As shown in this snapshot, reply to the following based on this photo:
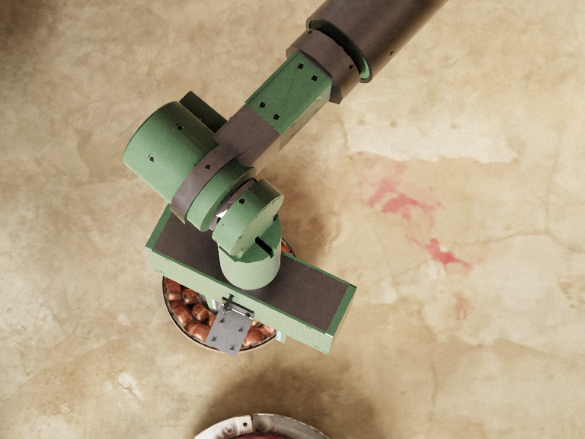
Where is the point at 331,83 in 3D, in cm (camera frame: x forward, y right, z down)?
(88.1, 2.6, -8.9)

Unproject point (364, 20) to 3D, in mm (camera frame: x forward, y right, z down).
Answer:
(878, 47, -130)

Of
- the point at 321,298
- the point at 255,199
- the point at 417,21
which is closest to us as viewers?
the point at 255,199

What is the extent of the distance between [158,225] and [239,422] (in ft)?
0.975

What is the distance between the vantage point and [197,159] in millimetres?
847

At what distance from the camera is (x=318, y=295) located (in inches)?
38.88

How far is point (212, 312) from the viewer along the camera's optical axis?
1259mm

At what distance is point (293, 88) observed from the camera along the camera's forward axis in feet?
2.863

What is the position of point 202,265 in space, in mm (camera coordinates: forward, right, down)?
(992, -66, 34)

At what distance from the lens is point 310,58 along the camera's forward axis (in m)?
0.878

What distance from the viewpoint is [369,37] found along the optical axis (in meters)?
0.878

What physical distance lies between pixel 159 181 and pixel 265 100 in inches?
3.39

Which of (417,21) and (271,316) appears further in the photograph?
(271,316)

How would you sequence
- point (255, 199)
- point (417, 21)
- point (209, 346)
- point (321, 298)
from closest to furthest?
point (255, 199), point (417, 21), point (321, 298), point (209, 346)

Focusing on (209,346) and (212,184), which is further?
(209,346)

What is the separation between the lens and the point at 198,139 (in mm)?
853

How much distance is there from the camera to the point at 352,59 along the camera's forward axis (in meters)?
0.890

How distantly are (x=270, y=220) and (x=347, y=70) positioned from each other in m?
0.110

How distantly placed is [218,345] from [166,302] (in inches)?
8.79

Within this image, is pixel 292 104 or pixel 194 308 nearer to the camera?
pixel 292 104

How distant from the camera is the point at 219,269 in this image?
3.253 feet

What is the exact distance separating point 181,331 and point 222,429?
0.323 ft

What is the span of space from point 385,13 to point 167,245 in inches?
9.65
